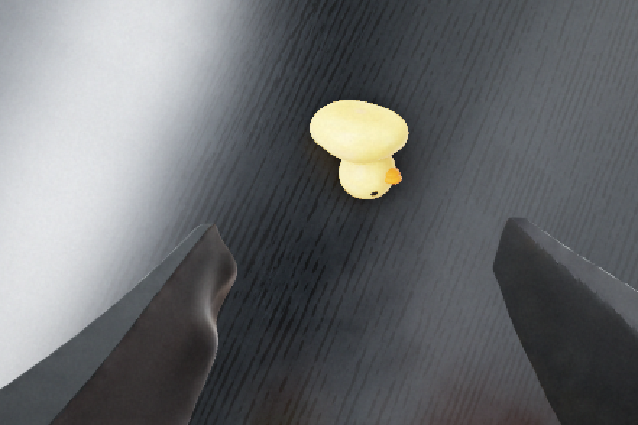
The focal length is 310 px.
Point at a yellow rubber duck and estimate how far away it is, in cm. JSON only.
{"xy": [342, 125], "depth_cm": 13.2}
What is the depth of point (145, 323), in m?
0.053
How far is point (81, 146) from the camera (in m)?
0.156
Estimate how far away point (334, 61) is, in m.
0.171
